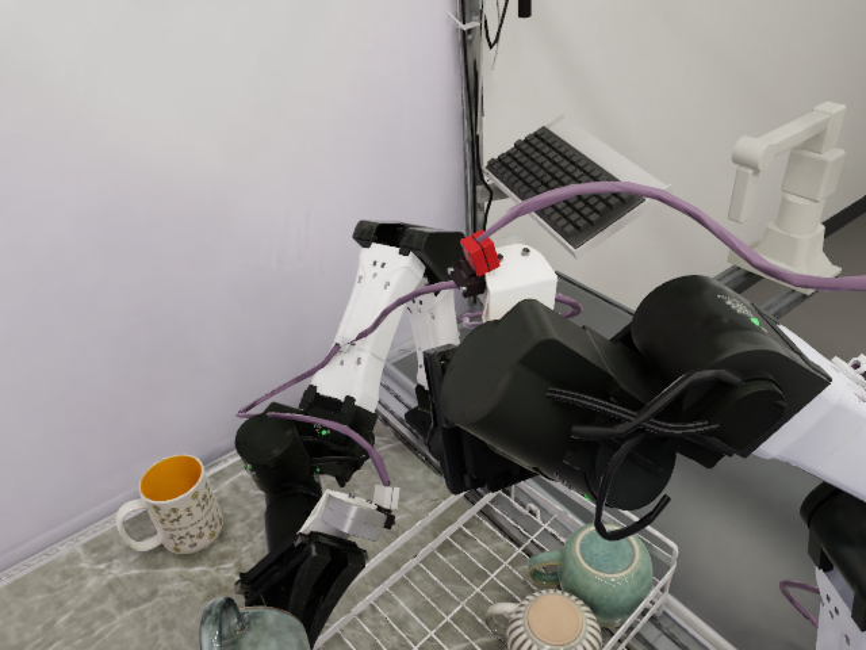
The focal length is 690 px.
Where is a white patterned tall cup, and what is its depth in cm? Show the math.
Position in the image: (191, 519)
Edges: (148, 468), (182, 553)
Span in the image = √((182 - 148)² + (553 - 468)²) = 92 px
True span ≈ 13.0 cm
Depth = focal length · true span / span in the image = 690 · 13.0 / 92 = 97.5 cm
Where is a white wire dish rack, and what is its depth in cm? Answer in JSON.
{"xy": [378, 593], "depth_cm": 86.6}
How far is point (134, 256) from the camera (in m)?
0.962
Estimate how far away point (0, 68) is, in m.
0.772
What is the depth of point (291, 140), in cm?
103.1
